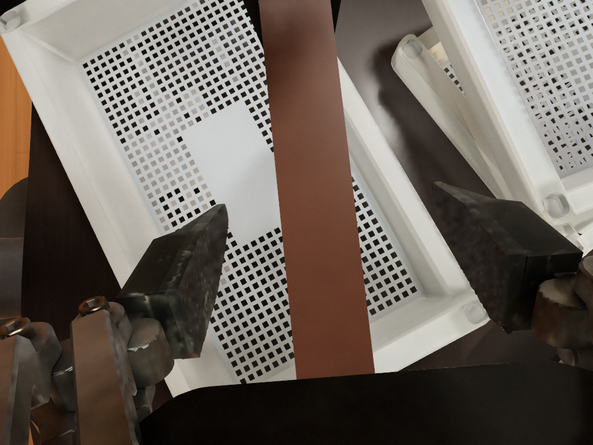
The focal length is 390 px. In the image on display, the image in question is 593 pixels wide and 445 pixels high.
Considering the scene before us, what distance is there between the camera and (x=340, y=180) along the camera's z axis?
4.95 inches

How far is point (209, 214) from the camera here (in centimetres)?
12.4

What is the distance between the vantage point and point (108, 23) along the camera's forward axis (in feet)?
1.486

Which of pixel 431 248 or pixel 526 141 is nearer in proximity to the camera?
pixel 526 141

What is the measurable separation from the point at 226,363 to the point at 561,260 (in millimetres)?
405

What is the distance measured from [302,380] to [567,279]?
0.060m

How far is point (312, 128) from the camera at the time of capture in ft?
0.420

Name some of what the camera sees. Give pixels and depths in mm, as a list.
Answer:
- white perforated tray [224,149]: 456 mm

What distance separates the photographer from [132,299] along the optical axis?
84 millimetres

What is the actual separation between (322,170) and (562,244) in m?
0.068

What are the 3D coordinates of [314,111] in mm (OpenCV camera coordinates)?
(6, -36, 129)

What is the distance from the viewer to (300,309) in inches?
4.84

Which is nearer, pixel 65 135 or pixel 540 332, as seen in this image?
pixel 540 332

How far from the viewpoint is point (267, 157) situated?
0.452 m

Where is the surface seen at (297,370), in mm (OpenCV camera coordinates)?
(0, 46, 121)

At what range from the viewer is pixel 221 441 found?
49 millimetres

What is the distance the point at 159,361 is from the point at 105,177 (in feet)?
1.266

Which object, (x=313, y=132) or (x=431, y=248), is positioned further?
(x=431, y=248)
